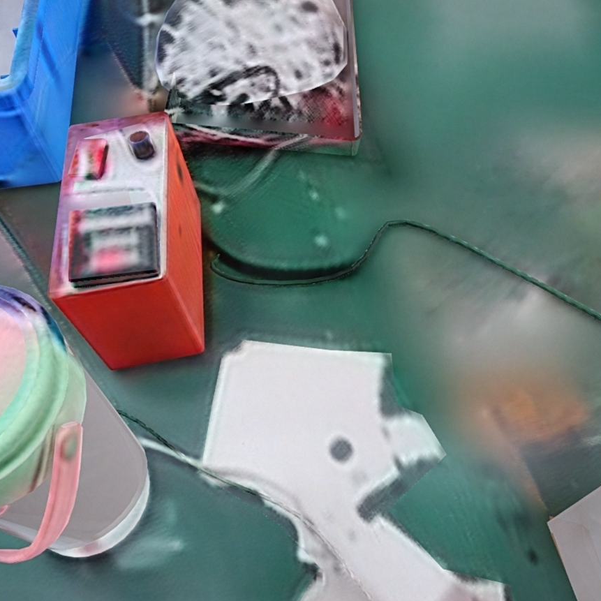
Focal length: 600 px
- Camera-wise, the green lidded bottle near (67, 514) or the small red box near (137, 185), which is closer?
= green lidded bottle
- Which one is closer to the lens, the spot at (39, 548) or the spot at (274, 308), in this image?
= spot at (39, 548)
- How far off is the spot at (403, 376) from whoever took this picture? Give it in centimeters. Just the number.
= 41.8
